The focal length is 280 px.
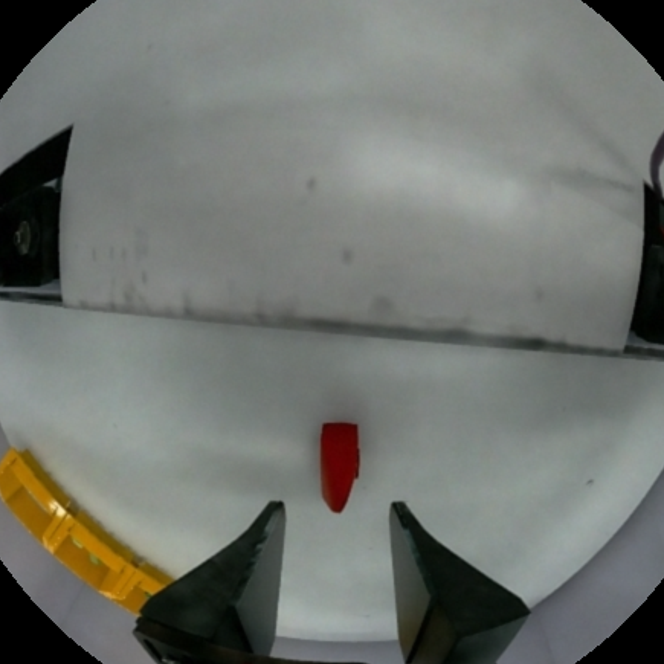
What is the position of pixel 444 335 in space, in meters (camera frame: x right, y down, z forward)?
(0.055, 0.002, 0.131)

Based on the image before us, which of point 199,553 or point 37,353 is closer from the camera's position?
point 37,353

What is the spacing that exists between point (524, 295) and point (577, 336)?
5.6 cm

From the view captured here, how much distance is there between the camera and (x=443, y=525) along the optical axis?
0.600 feet

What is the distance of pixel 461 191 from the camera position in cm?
11.0

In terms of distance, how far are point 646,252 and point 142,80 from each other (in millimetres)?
358

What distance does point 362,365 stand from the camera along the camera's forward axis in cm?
14.2

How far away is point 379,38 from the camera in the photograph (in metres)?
0.086

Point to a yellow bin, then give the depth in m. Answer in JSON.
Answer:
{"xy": [122, 564], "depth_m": 0.216}

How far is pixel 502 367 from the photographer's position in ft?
0.457

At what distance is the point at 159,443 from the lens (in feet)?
0.551

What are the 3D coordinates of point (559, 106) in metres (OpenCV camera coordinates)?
(0.132, -0.132, 0.086)

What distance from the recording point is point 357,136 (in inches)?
4.15

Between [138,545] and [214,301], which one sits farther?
[138,545]

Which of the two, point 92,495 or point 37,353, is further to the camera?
point 92,495

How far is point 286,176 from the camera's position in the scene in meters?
0.112

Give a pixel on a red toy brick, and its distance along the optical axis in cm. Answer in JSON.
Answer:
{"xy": [333, 448], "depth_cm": 13.4}

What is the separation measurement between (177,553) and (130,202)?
1.178 feet

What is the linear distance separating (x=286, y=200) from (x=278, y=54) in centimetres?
8.6
